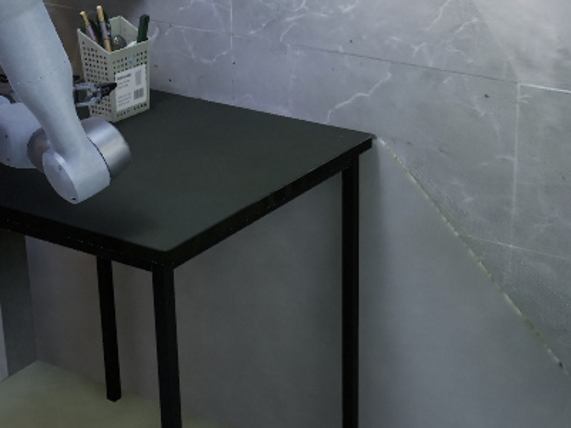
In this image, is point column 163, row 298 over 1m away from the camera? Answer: yes
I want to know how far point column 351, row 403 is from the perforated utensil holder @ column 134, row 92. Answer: approximately 0.7m
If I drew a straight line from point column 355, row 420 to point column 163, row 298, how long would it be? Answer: approximately 0.7m
